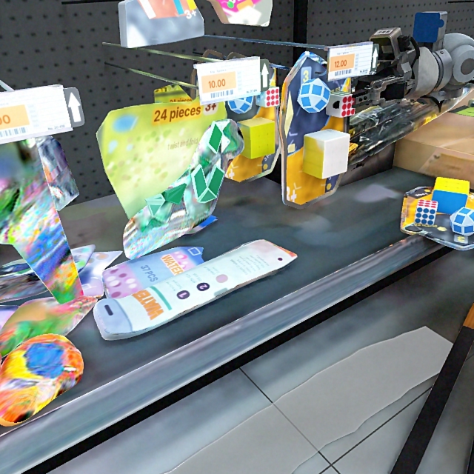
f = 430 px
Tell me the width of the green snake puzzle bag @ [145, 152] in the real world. 193 mm
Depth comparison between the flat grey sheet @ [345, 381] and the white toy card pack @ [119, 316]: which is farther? the flat grey sheet
